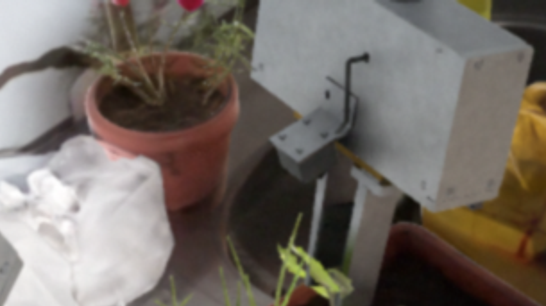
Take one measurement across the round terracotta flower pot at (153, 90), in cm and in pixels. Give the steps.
Real size ≈ 11.3 cm
Edge pixels: (86, 112), (239, 112)
Apparent size = 239 - 86 = 153 px
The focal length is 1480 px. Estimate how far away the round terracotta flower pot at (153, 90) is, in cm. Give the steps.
Depth = focal length * real size / apparent size = 1480 * 11.3 / 153 = 109.3 cm
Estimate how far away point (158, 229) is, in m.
1.06
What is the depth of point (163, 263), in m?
1.06
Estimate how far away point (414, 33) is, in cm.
71.1
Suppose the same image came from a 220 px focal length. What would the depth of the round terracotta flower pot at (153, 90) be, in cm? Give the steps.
Depth = focal length * real size / apparent size = 220 * 11.3 / 153 = 16.2 cm
